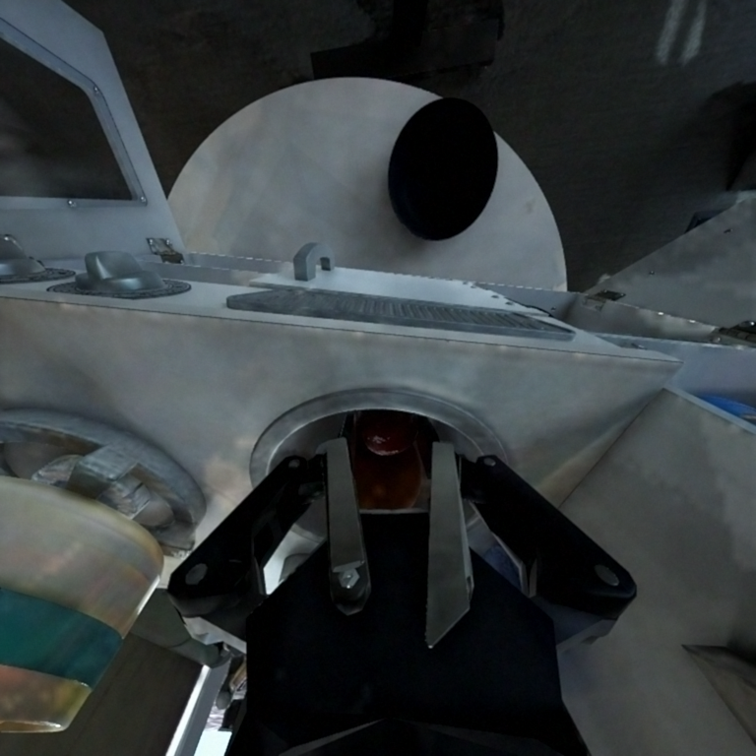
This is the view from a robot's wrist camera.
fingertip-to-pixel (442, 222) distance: 44.7 centimeters
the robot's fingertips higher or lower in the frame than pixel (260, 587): higher
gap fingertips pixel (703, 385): 29.3 centimeters
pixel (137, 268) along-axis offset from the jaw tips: 1.5 centimeters
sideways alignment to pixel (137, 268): left by 15.3 centimeters
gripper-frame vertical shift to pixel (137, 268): up by 10.1 centimeters
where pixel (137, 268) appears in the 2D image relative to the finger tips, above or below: above
